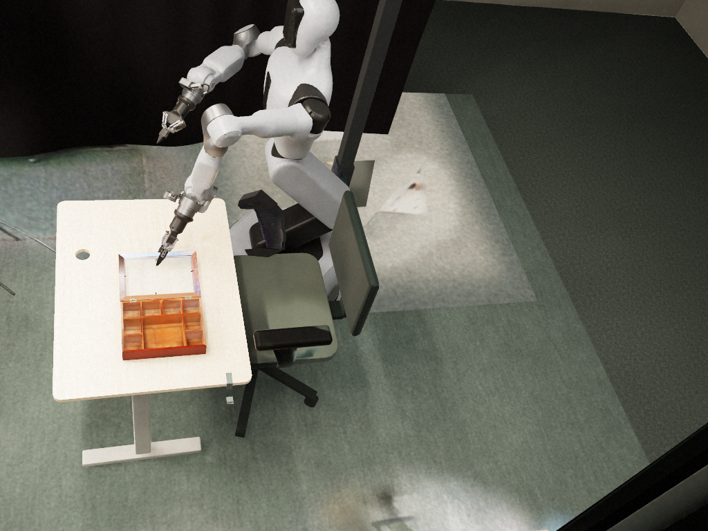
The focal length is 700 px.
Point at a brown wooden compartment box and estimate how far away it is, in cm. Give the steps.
Position in the image: (171, 311)
Edge pixels: (120, 307), (201, 303)
Size in the image = √((201 − 120)² + (307 − 303)²) = 81 px
Physical size ≈ 25.9 cm
Depth = focal length × physical size / size in the image = 700 × 25.9 / 81 = 223.8 cm
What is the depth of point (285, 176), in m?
2.703
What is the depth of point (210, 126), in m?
2.068
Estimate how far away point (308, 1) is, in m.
2.194
